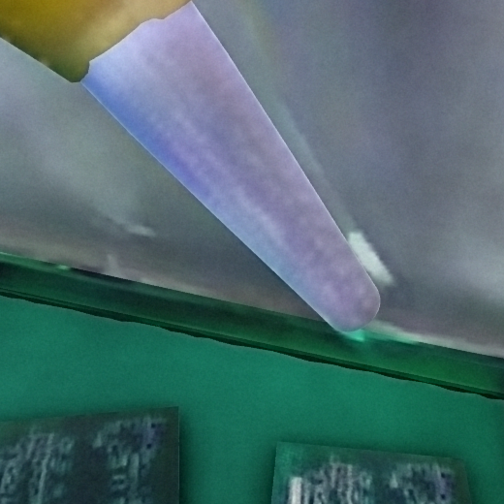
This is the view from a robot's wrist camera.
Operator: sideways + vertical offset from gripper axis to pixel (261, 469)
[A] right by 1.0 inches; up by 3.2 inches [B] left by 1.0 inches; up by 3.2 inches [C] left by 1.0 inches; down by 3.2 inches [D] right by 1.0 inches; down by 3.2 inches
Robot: [C] left by 1.0 inches; down by 3.2 inches
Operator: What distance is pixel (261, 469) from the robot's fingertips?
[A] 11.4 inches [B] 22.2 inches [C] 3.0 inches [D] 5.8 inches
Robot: [D] 5.8 inches
